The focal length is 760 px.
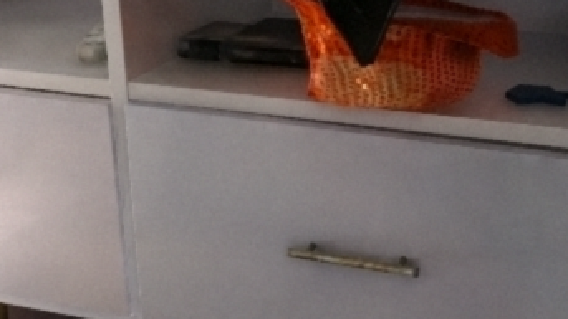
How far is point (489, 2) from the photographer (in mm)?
1089

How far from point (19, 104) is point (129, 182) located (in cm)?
14.6

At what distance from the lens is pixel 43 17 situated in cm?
112.7

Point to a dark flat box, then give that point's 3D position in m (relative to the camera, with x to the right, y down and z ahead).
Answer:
(282, 33), at (-0.001, -0.150, 0.926)

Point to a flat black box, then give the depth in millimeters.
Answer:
(209, 38), 896 millimeters

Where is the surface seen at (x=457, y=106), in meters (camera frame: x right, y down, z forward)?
(0.170, -0.052, 0.739)

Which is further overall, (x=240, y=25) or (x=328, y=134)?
(x=240, y=25)

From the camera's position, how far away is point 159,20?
2.831 feet

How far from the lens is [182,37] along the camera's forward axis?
90.2cm

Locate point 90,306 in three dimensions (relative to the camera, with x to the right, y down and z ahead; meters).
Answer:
(-0.232, 0.178, 0.931)

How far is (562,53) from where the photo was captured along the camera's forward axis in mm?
955

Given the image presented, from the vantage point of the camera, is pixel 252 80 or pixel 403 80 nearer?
pixel 403 80

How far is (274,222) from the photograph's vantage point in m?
0.801

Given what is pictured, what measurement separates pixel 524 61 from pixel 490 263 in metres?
0.296

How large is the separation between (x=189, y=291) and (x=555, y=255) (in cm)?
40.4

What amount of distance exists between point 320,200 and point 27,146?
0.342m

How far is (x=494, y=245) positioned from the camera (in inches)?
28.65

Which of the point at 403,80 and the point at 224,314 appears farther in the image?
the point at 224,314

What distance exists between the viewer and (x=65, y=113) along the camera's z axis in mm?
844
